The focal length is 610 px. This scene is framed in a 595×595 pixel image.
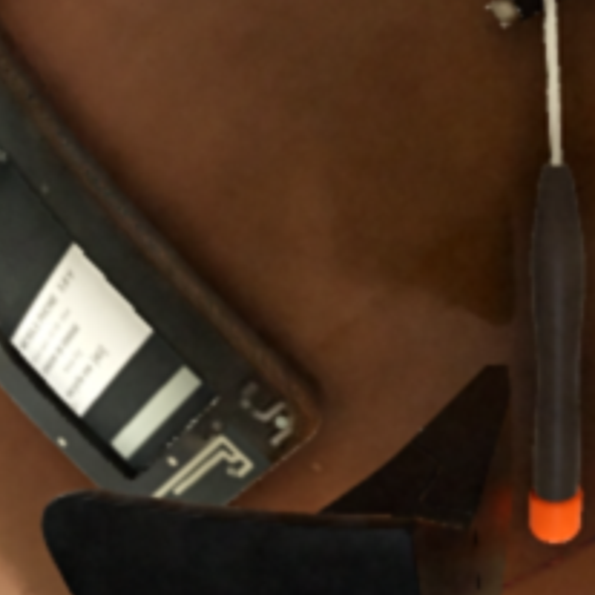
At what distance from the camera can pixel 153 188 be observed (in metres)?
0.13

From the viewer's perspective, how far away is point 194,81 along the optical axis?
11.8 cm

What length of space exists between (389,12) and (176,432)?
4.15 inches

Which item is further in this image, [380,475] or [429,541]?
[380,475]

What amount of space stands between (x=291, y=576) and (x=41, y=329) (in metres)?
0.13

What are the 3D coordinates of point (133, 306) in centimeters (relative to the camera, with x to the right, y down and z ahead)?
(-3.6, 0.3, 13.1)

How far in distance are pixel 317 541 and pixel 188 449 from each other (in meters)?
0.11

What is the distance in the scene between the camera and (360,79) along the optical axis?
108 millimetres

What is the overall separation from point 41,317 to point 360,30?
102 mm

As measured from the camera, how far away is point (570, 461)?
0.12 metres

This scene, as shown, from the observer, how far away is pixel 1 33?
128 mm

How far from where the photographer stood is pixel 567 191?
97 millimetres

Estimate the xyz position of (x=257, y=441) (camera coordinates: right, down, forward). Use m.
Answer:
(-0.010, 0.032, 0.135)

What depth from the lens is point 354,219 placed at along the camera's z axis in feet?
0.39

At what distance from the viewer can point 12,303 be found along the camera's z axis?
0.15 meters
